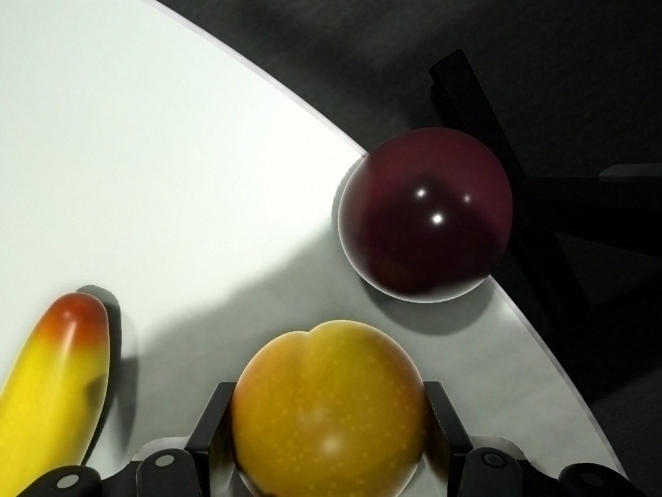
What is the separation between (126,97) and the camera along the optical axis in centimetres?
14.7

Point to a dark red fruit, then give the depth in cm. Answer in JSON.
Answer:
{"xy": [438, 178], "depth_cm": 10.7}

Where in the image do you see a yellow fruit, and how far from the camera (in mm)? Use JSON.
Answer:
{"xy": [347, 441], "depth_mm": 103}

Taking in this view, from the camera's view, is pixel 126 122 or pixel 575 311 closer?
pixel 126 122

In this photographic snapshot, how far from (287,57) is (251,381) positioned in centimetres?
83.9

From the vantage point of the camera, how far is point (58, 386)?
0.136 m

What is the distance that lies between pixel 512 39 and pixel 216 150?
890mm

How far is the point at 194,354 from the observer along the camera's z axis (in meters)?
0.164

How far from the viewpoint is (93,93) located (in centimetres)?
14.6

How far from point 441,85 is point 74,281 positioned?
729 mm

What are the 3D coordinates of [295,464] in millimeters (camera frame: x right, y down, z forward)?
(-9, 54, 103)

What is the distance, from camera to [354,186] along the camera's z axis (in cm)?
12.1

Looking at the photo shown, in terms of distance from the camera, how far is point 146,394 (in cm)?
16.7

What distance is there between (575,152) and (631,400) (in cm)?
60.2

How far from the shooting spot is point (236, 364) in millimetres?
165

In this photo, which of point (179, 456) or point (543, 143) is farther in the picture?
point (543, 143)

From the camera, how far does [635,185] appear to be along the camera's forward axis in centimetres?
49.0

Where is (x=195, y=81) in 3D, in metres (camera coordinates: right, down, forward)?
(-0.048, -0.059, 0.146)

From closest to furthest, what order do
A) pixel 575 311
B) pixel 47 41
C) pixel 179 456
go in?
1. pixel 179 456
2. pixel 47 41
3. pixel 575 311
